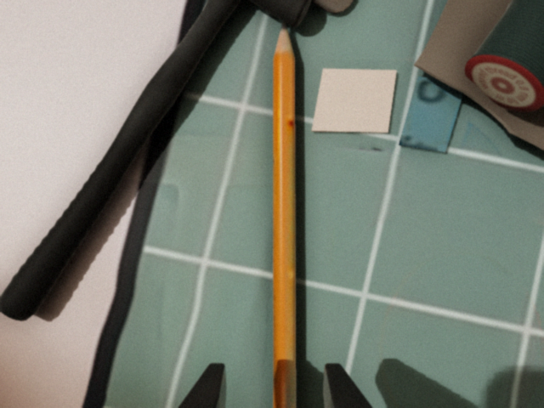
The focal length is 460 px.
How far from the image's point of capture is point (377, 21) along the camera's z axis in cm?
16.7

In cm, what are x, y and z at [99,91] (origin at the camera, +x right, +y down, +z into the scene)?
(-6.1, -4.0, 16.5)

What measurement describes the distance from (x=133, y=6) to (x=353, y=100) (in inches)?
3.36

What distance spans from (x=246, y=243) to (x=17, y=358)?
0.087 metres

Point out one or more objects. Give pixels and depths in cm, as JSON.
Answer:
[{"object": "yellow pencil", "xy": [285, 76], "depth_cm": 15.7}, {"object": "pale pink-beige square", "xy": [348, 110], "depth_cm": 16.3}, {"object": "blue card", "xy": [425, 114], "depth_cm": 16.3}, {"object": "black hammer", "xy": [124, 147], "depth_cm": 15.3}]

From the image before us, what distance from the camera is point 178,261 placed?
0.530 feet

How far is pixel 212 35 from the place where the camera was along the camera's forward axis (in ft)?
0.518

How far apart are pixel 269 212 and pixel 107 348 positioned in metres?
0.073

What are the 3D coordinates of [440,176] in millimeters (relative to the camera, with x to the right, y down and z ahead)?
(59, -10, 164)

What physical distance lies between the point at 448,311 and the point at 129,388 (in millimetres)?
113

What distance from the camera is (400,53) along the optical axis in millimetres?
166

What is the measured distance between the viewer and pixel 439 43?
0.158 m

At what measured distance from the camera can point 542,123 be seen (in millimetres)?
160

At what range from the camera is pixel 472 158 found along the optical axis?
164mm

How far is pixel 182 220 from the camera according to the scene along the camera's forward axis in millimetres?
162
